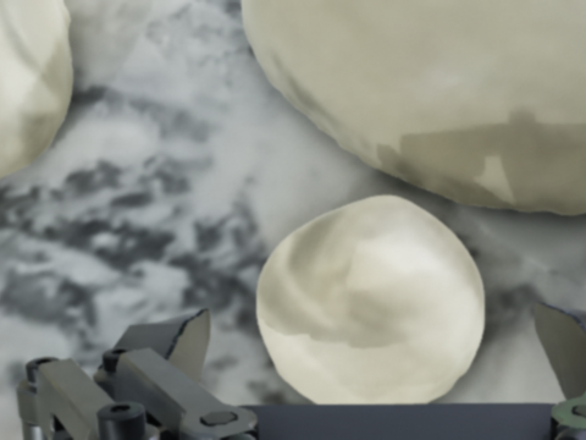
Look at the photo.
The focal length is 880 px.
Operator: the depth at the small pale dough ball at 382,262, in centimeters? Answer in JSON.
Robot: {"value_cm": 22}
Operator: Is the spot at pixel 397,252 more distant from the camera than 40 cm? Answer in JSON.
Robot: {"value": false}
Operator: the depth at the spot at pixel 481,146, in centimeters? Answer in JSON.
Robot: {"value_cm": 25}
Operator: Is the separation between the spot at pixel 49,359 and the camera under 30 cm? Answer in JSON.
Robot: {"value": true}
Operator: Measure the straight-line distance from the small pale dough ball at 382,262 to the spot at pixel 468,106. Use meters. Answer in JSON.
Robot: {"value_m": 0.05}
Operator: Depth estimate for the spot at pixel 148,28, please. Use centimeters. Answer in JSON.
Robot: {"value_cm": 31}
